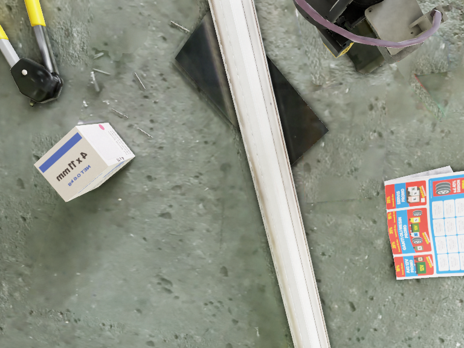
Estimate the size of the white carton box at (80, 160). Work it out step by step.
Physical size ≈ 15.4 cm
Edges: (52, 185), (115, 132)
Size in the image = sqrt((115 - 52)^2 + (185 - 132)^2) = 82 px
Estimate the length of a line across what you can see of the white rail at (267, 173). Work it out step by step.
Physical size ≈ 7.7 cm
Edges: (252, 178), (291, 168)
Size in the image = sqrt((291 - 252)^2 + (178 - 168)^2) = 40 px
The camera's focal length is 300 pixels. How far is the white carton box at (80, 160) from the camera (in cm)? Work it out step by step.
Depth = focal length * physical size / size in the image = 300 * 15.4 / 82 = 56.3 cm
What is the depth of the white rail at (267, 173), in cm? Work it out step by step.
Depth = focal length * physical size / size in the image = 300 * 7.7 / 40 = 57.8 cm
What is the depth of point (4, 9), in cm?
59.0
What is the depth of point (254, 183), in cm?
59.2
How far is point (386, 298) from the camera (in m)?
0.629
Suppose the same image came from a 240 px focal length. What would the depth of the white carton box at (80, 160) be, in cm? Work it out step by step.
Depth = focal length * physical size / size in the image = 240 * 15.4 / 82 = 45.1 cm
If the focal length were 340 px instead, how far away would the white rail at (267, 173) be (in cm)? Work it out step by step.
Depth = focal length * physical size / size in the image = 340 * 7.7 / 40 = 65.5 cm
